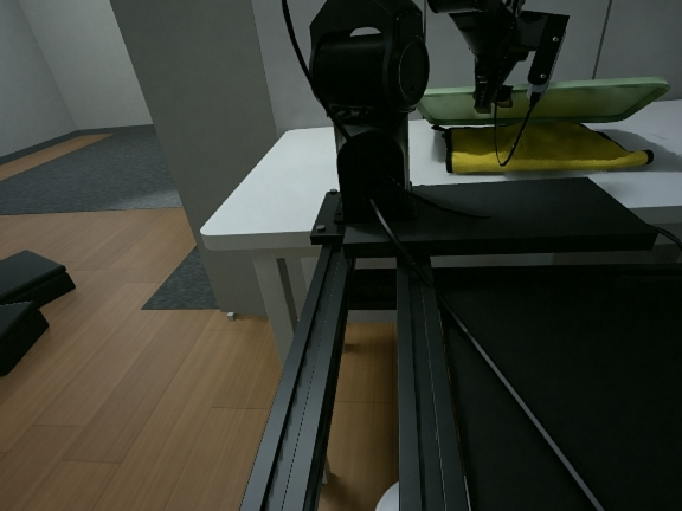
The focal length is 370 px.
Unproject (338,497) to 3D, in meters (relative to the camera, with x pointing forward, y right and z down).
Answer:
(0.911, -0.006, 0.592)

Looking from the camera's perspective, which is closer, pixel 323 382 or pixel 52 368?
pixel 323 382

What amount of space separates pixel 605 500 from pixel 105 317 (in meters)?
1.858

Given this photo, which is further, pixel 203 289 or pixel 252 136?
pixel 203 289

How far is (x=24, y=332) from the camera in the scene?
1.480 meters

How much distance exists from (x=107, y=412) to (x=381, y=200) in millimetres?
1292

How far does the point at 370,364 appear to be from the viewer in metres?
1.252

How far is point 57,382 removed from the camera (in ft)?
4.387

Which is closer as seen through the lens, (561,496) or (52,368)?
(561,496)

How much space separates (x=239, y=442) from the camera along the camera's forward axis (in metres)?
1.063

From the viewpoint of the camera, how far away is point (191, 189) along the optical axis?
123.9 centimetres

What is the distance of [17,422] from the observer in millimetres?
1207

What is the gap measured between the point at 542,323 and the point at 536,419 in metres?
0.092

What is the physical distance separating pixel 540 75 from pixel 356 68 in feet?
0.926

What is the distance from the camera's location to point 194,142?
3.736ft

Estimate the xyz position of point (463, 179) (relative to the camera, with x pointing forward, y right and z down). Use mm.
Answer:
(592, 196, -122)

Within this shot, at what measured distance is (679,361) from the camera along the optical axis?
0.781ft
